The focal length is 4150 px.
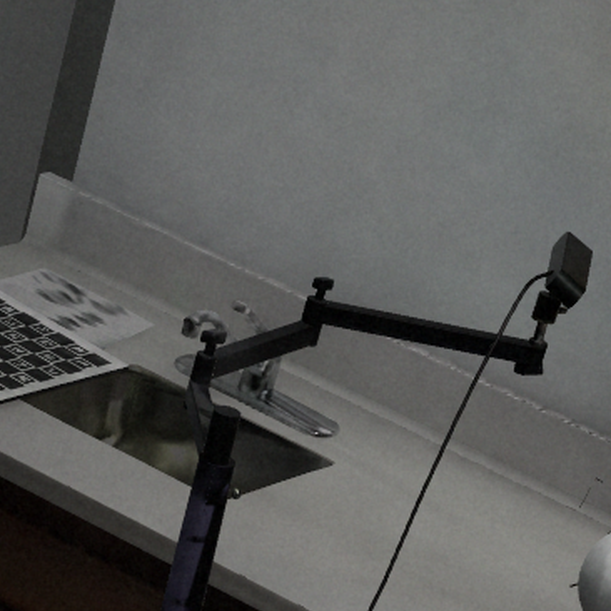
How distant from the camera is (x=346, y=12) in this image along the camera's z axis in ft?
17.575

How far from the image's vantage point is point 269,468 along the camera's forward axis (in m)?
5.253

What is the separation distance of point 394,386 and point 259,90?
0.431m

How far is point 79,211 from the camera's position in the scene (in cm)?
562.4

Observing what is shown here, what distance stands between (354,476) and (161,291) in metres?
0.529

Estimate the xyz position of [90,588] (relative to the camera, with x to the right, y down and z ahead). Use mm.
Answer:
(-256, 338, 4950)

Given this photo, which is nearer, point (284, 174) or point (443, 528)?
point (443, 528)

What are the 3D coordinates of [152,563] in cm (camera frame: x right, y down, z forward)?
(-18.0, 30.4, 489.2)

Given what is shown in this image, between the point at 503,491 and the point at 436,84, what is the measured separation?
527 mm

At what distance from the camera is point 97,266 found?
5621 millimetres

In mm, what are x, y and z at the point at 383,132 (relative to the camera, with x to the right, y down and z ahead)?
(100, -223, 5352)

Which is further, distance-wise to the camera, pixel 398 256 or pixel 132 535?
pixel 398 256

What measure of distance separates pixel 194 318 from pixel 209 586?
418 millimetres

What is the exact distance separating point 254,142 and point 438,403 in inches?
17.03

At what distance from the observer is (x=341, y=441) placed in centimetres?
526.8

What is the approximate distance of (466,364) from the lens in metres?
5.333

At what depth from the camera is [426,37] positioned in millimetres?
5294

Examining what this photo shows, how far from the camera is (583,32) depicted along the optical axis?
5165mm

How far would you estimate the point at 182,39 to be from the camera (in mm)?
5508

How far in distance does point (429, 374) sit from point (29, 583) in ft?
2.135
